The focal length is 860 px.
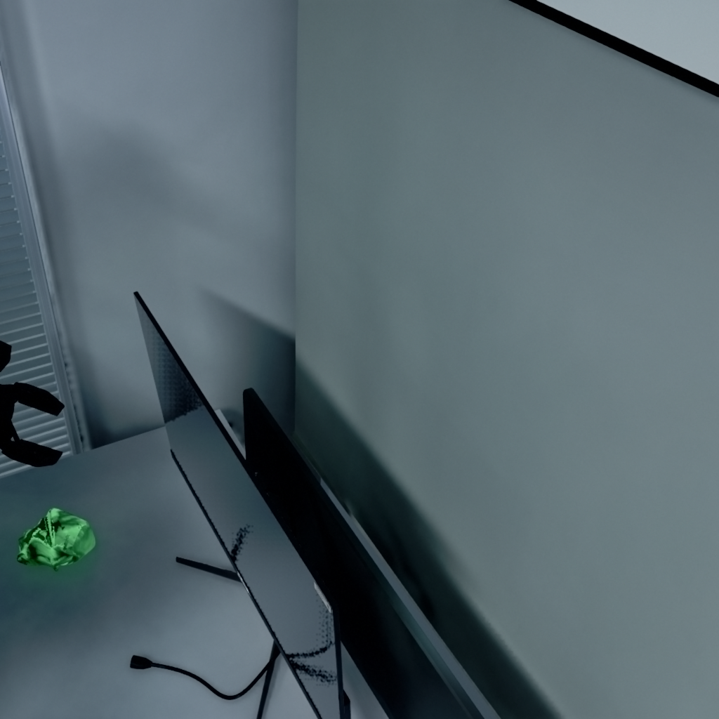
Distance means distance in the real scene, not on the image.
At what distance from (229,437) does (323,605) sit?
25.5 centimetres

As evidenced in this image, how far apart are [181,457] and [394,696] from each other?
0.52 meters

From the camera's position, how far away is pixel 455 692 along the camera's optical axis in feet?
3.46

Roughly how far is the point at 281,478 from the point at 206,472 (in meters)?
0.16

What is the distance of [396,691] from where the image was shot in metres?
1.23

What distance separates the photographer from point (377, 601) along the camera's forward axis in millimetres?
1191

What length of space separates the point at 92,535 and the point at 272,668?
398 mm

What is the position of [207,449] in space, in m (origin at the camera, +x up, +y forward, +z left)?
(-0.126, 1.214, 0.214)

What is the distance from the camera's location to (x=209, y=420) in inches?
44.31

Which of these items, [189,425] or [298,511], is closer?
[189,425]

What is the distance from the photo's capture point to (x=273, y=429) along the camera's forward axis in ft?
4.57

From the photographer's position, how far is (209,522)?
1.43 metres

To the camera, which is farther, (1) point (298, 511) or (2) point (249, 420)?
(2) point (249, 420)

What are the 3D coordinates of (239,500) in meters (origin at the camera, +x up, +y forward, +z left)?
(-0.186, 1.138, 0.158)

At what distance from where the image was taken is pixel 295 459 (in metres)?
1.34

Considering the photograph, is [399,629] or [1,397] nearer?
[399,629]

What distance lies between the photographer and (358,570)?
1.22m

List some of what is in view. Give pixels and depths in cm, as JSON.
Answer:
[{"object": "black cable", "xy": [138, 663], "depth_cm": 133.4}, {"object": "green cloth", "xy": [58, 546], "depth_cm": 142.1}, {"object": "computer monitor", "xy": [246, 522], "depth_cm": 114.9}]
